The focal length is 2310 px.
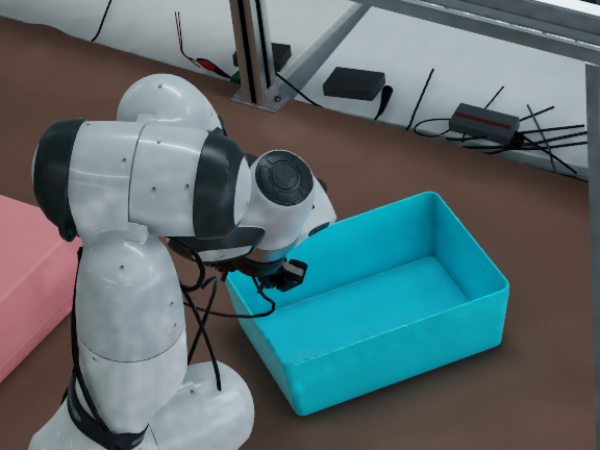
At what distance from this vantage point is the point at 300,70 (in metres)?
3.688

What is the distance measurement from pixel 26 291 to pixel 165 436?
2.411 feet

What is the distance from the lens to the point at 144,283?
88.78 inches

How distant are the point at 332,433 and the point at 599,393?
4.105ft

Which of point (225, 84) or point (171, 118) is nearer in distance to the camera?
point (171, 118)

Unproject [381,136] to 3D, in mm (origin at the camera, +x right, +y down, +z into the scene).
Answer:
(122, -132, 3462)

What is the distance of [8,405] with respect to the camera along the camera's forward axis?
307.9 centimetres

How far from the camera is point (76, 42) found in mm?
3744

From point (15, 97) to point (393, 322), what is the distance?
2.751 feet

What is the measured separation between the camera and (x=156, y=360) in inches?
91.37

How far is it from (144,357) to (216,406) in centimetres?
17.8

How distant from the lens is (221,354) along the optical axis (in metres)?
3.117

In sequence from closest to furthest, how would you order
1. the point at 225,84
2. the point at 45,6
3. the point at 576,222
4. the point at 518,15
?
the point at 518,15
the point at 576,222
the point at 225,84
the point at 45,6

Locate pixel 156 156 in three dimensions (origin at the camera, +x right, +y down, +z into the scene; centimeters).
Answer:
(-14.0, -6.7, 226.2)

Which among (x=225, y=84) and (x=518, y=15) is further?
(x=225, y=84)

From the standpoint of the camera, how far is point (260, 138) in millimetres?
3490

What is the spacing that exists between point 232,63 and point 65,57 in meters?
0.275

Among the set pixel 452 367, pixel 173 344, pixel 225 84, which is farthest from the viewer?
pixel 225 84

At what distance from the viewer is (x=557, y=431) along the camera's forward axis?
294.0 centimetres

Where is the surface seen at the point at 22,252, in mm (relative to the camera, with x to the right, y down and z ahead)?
(-380, 38, 3160)

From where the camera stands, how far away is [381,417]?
9.816 ft

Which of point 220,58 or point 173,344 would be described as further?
point 220,58

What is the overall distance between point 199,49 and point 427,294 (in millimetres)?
739
